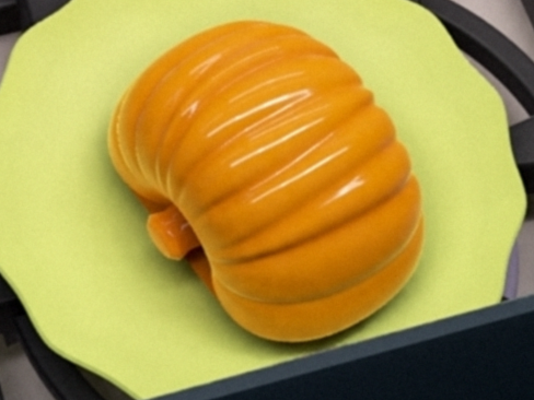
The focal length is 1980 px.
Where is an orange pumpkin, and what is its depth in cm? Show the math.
Location: (310, 209)
Opposite edges: (177, 44), (368, 315)
Apparent size = √((368 − 177)² + (315 − 44)²) = 332 px
Real size ≈ 6.1 cm
Distance = focal length × real size / apparent size = 1980 × 6.1 / 332 = 36.4 cm
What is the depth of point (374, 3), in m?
0.400
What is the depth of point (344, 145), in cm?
35.0
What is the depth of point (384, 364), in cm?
22.8
